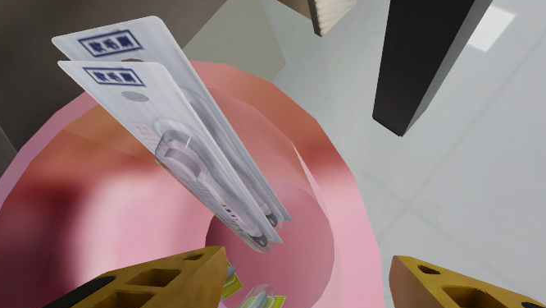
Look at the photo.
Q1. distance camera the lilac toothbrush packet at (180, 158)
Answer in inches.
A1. 5 inches

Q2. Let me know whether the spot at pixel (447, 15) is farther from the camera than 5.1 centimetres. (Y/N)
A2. Y

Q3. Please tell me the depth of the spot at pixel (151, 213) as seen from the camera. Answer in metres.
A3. 0.24 metres

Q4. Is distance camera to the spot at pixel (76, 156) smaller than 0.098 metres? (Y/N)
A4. N

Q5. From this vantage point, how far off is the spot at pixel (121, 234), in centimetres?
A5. 22 centimetres

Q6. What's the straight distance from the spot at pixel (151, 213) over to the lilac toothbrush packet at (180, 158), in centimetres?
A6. 14 centimetres

